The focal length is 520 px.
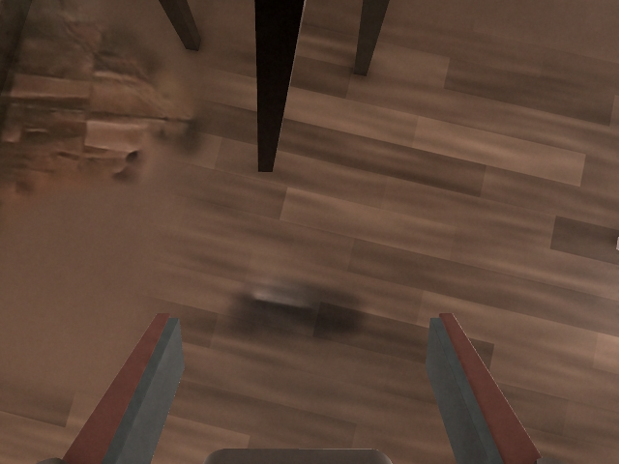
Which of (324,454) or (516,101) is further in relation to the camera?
(516,101)

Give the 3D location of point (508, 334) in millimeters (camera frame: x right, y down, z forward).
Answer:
(346, 179, 912)

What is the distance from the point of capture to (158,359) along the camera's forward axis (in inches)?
5.65

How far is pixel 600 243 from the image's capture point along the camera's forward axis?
3.059 feet

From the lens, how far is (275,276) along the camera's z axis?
0.93m

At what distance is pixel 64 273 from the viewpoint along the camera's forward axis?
929mm

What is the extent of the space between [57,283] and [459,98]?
800mm

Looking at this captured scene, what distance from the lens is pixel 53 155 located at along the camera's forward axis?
3.141ft

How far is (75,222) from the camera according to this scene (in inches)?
37.04

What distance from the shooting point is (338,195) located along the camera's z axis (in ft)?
3.10

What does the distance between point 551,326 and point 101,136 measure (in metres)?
0.87

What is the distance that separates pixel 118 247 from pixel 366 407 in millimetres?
516

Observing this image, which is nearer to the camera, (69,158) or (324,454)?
(324,454)

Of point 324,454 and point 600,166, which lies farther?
point 600,166

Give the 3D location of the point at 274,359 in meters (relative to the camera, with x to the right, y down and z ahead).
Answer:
(-0.061, 0.220, 0.908)

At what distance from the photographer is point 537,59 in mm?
978

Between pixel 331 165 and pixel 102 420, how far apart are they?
2.798 feet
